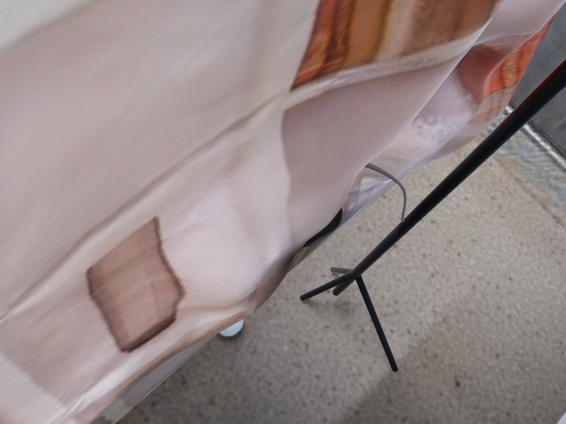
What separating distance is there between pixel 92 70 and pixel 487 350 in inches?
57.66

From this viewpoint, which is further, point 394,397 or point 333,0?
point 394,397

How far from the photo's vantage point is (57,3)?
13.8 cm

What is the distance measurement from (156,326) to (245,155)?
176 mm

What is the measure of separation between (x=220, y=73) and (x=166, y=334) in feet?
0.891

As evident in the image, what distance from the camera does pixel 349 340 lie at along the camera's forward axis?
4.513 feet

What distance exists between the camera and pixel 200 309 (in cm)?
44.9

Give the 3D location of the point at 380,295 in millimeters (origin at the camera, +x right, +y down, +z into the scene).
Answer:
(270, 231, 1438)

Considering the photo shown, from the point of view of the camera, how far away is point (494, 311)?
1475mm

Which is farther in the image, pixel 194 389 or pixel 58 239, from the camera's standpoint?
pixel 194 389

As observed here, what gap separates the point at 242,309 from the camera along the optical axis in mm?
476

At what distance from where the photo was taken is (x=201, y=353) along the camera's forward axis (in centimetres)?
130.2

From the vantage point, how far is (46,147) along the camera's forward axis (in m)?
0.172

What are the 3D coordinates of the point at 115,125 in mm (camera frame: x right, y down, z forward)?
(-68, -35, 209)

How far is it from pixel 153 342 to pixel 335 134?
0.231m

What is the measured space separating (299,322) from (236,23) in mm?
1208

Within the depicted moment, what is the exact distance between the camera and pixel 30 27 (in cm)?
13.7

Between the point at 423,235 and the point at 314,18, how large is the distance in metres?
1.329

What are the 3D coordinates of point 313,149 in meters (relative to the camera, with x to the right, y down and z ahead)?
(0.023, -0.047, 0.387)

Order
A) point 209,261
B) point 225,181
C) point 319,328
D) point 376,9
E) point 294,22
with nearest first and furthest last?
point 294,22 → point 376,9 → point 225,181 → point 209,261 → point 319,328

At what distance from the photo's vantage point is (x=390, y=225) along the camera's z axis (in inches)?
60.13

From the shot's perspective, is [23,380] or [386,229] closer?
[23,380]

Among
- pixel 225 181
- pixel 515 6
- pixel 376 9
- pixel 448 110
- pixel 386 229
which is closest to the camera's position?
pixel 376 9
